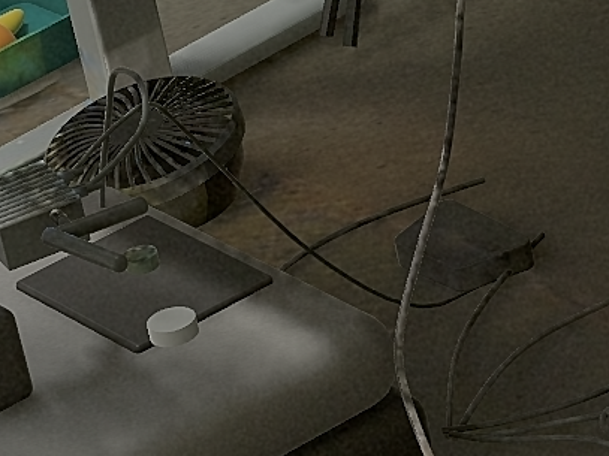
Which is nearer to the camera, would you say: the spot at pixel (264,292) or the spot at pixel (338,65)? Answer in a sentence. Of the spot at pixel (264,292) and the spot at pixel (338,65), the lower depth value goes to the spot at pixel (264,292).
Which is nearer to the camera, would you say: the spot at pixel (225,51) or the spot at pixel (99,364)? Answer in a sentence. Of the spot at pixel (225,51) and the spot at pixel (99,364), the lower depth value goes to the spot at pixel (99,364).
Is the spot at pixel (596,189) at less than 9ft from the camera? (Y/N) N
What depth does the camera see the spot at pixel (398,180) at? Answer in a sentence. By my estimate, the spot at pixel (398,180) is 14.3ft from the camera.
What's the depth to the spot at pixel (561,274)? Answer in a sentence. From the viewpoint of this photo, the spot at pixel (561,274) is 13.5ft away.
What is the true 3D distance from the spot at pixel (398,180) to the spot at pixel (338,65)? Answer in a sentence. The actual distance between the spot at pixel (398,180) and the spot at pixel (338,65) is close to 1.0ft.
How far off is the spot at pixel (264,292) from the spot at pixel (99,364)? Answer in a sentence. A string stretched from the spot at pixel (99,364) to the spot at pixel (264,292) would measure 0.5ft.
